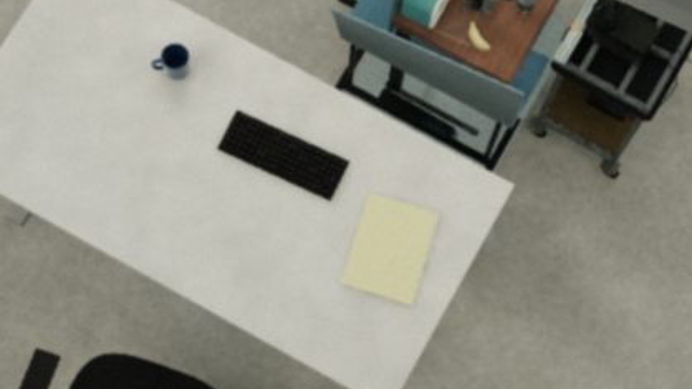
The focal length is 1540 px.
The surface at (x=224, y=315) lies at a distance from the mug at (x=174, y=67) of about 75 centimetres.
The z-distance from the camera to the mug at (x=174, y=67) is 447 centimetres.
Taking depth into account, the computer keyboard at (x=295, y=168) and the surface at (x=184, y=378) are 70 centimetres apart.
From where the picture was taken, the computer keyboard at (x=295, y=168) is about 438 centimetres away.
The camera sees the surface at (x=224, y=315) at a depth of 428 centimetres.
